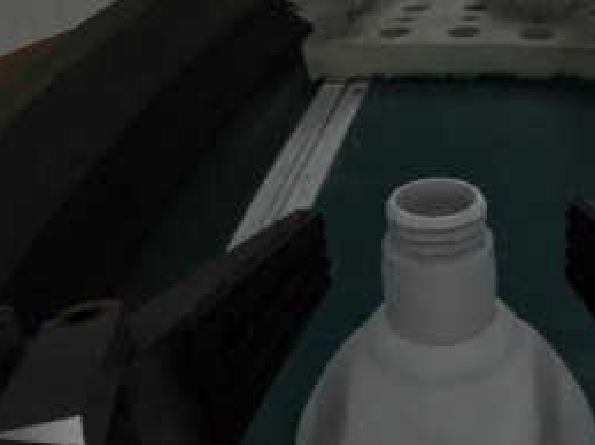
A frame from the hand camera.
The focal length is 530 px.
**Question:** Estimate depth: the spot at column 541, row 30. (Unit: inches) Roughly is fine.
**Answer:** 16 inches

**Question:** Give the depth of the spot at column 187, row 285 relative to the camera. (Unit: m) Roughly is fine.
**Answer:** 0.08 metres

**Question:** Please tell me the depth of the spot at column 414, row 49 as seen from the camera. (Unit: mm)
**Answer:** 421 millimetres

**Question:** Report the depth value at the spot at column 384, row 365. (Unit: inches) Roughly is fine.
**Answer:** 6 inches

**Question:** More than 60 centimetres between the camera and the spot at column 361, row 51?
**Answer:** No

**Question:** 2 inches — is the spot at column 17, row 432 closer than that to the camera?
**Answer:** Yes

